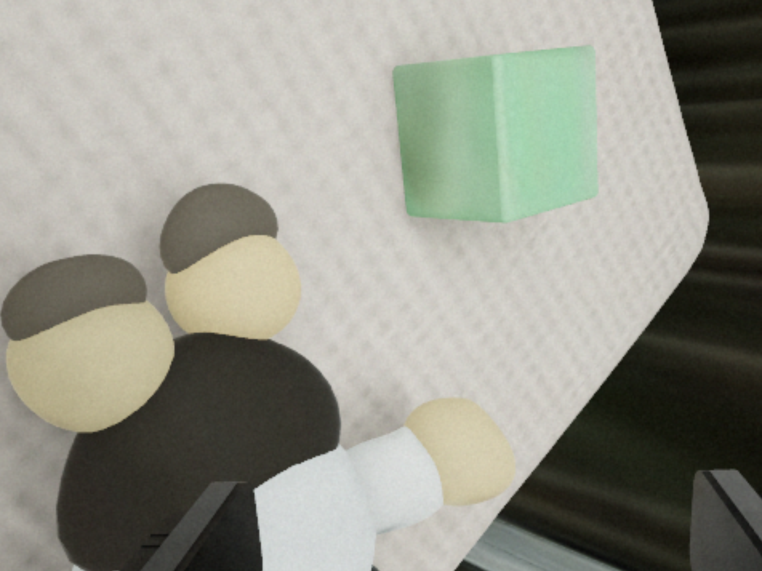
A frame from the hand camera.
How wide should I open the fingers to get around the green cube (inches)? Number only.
2.8
